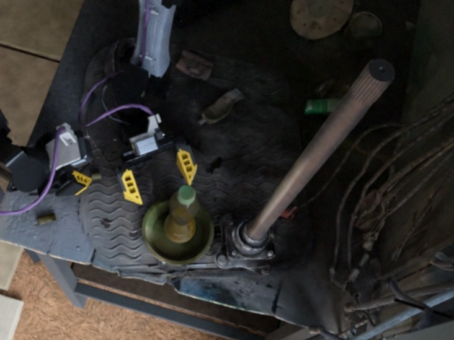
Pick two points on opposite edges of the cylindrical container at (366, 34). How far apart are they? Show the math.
Physical span ≈ 6.5 cm
Edges: (347, 25), (375, 39)
Apparent span = √((375 − 347)² + (39 − 25)²) = 31 px
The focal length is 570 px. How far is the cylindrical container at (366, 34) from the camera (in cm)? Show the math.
Depth = focal length × physical span ÷ apparent span = 570 × 6.5 ÷ 31 = 119.5 cm
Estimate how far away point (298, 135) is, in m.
1.17
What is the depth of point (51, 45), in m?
2.33
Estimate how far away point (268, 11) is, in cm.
127.1
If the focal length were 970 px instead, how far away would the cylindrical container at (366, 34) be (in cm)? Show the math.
Depth = focal length × physical span ÷ apparent span = 970 × 6.5 ÷ 31 = 203.4 cm
